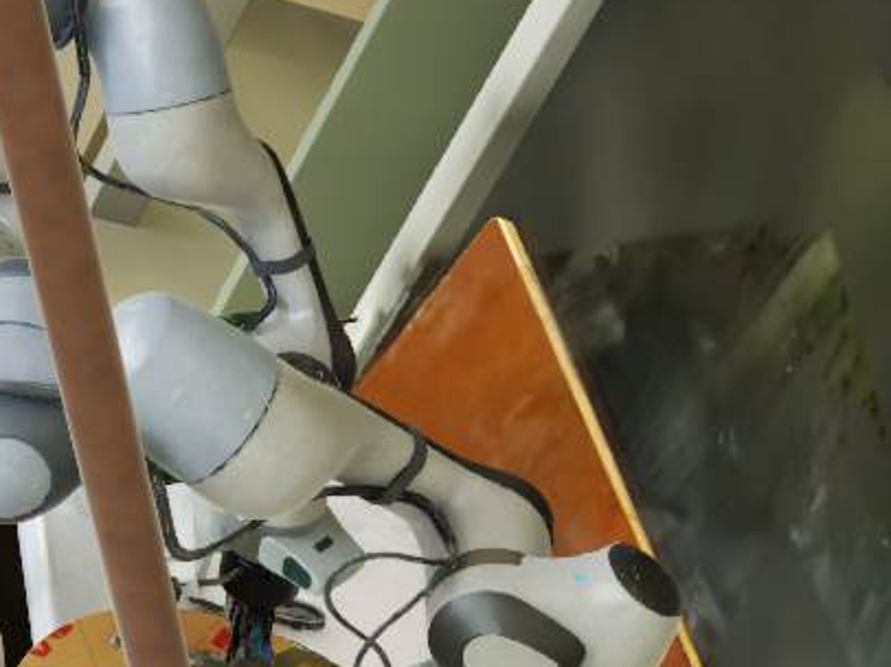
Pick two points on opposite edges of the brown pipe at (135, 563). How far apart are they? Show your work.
True size ~ 3.8 cm
Edge pixels: (103, 571), (166, 556)
Size in pixels = sqrt((166 - 103)**2 + (571 - 556)**2) = 65 px
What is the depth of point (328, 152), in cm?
442.4
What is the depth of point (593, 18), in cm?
343.0
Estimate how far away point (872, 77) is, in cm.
289.9
